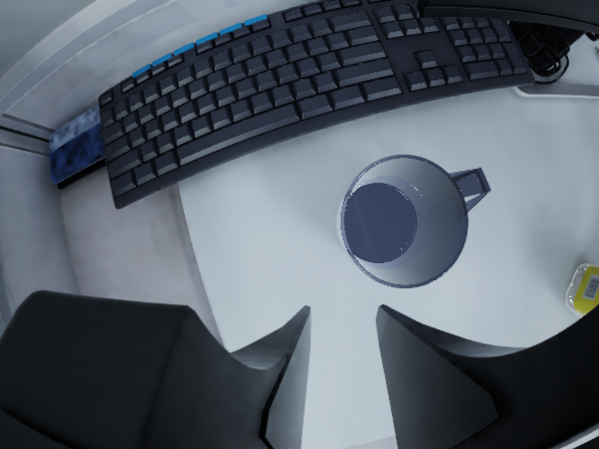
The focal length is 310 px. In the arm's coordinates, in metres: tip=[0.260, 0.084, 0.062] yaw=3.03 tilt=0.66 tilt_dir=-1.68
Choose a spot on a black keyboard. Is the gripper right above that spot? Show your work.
Black keyboard: at (329, 50)
Going straight down, the gripper lands at: (333, 270)
Offset right in the image ≈ -0.003 m
Offset up in the image ≈ 0.191 m
Image right, in the arm's axes = (cos(yaw), sin(yaw)) = (cos(3.03), sin(3.03)) = (-0.994, 0.111)
Image up, in the arm's axes = (-sin(yaw), cos(yaw)) = (-0.111, -0.994)
Move = offset right * image right + offset up * image up = -0.003 * (-0.994, 0.111) + 0.191 * (-0.111, -0.994) = (-0.018, -0.190) m
New position = tip + move = (0.260, 0.084) + (-0.018, -0.190) = (0.242, -0.106) m
Distance to move = sqrt((-0.018)^2 + (-0.190)^2) = 0.191 m
Lined up (within 0.02 m)? 0.191 >= 0.02, so no
